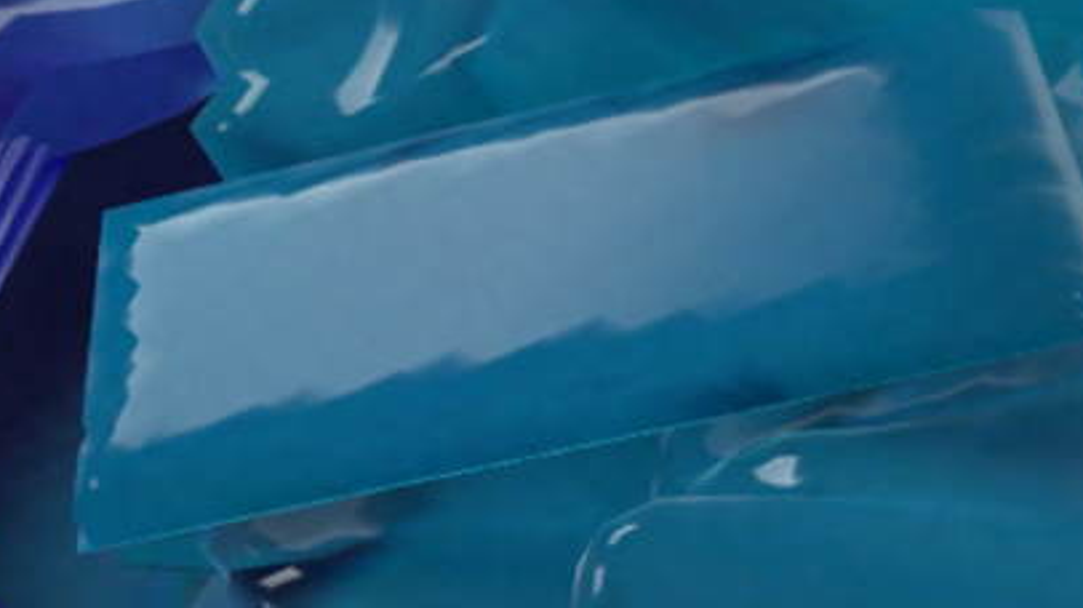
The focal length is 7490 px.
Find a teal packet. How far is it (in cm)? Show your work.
Position in the image: (217, 294)
Endpoints: (88, 374), (1077, 162)
Size in the image = √((1077 - 88)² + (374 - 162)²) = 1011 px
Real size ≈ 7.0 cm
Distance from the camera = focal length × real size / size in the image = 7490 × 7.0 / 1011 = 51.9 cm
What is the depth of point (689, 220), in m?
0.513
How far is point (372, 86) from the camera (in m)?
0.541
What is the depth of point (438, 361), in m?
0.507
